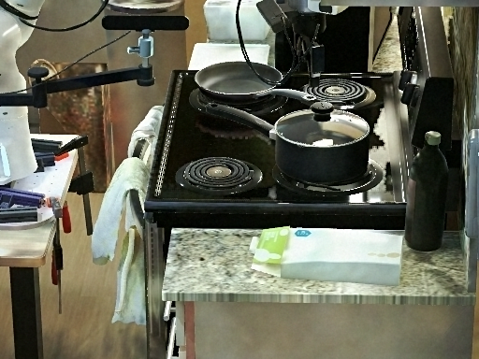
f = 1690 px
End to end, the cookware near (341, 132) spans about 0.2 m.
